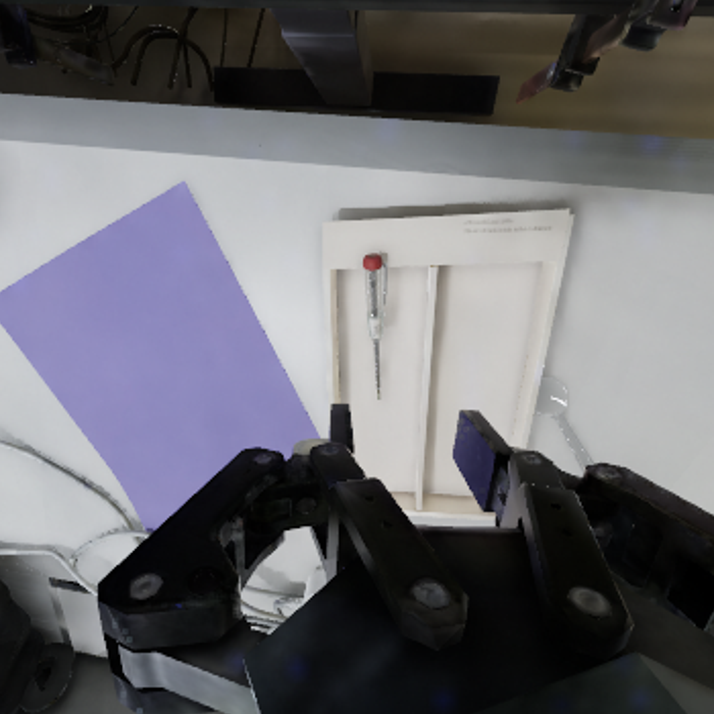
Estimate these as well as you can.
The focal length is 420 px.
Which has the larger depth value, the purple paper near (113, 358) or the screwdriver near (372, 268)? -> purple paper
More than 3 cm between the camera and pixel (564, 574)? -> Yes
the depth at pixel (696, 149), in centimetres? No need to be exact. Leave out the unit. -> 35
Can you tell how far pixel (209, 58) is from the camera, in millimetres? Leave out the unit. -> 973
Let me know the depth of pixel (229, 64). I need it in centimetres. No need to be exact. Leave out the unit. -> 97
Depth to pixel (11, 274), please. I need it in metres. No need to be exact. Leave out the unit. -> 0.40
